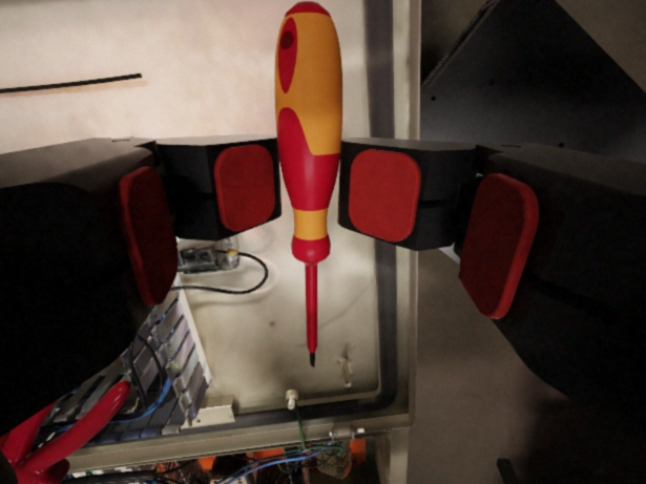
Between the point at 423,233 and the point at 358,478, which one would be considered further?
the point at 358,478

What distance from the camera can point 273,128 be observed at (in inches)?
7.59

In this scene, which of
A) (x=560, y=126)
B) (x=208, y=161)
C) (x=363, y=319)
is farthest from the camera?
(x=560, y=126)

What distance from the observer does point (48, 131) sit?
0.184 metres

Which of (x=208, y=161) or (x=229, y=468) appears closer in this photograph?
(x=208, y=161)

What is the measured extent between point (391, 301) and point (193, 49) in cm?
21.3

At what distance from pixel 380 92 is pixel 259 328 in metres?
0.195

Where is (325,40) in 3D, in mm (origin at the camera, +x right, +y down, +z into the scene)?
(1, -73, 108)

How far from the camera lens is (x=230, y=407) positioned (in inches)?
10.09

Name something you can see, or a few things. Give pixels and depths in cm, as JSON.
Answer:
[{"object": "black wire", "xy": [120, 78], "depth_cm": 17.1}]

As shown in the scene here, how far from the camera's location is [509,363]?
144.1 cm

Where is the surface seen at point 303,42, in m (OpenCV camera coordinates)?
(-0.007, -0.071, 0.107)

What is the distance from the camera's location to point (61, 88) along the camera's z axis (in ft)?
0.579

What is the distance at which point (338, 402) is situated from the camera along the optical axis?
0.886ft

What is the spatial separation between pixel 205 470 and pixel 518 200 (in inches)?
28.38

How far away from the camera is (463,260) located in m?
0.091

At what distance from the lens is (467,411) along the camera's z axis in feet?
5.220

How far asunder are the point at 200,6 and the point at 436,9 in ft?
3.444
